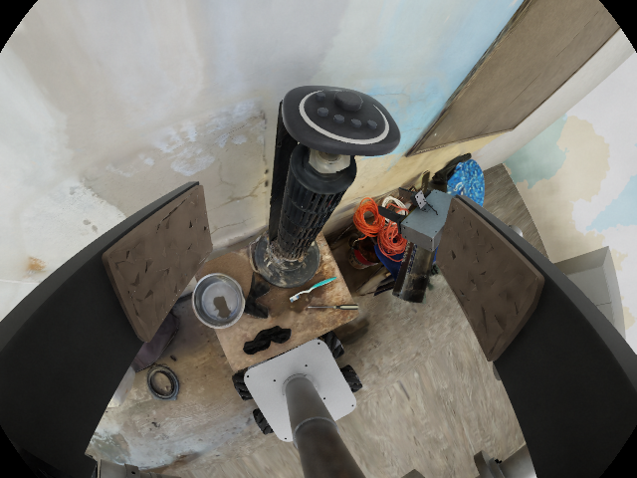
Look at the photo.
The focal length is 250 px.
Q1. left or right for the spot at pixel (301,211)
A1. Left

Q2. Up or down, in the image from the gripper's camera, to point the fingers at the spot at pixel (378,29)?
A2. Up

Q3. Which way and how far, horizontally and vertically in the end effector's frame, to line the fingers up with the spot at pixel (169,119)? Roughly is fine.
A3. Left by 0.25 meters and up by 0.05 meters

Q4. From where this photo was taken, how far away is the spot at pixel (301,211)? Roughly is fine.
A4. 0.40 meters

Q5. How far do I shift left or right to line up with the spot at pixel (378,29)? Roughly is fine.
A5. Right by 0.08 meters

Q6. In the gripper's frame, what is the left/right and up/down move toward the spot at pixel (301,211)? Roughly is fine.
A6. Left by 0.04 meters and down by 0.12 meters

